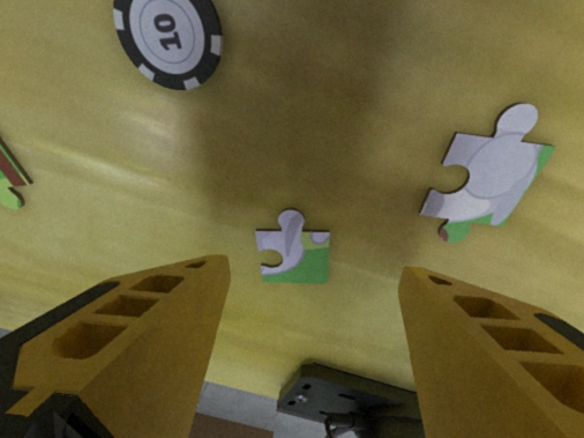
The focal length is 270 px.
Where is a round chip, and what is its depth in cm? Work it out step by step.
Position in the image: (159, 44)
Edge pixels: (116, 32), (222, 32)
Span in the image = 222 - 116 = 106 px
Real span ≈ 4.1 cm
Distance = focal length * real span / span in the image = 270 * 4.1 / 106 = 10.4 cm
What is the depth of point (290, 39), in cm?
10.0
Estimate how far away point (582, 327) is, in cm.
17.2
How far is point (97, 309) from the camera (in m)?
0.06
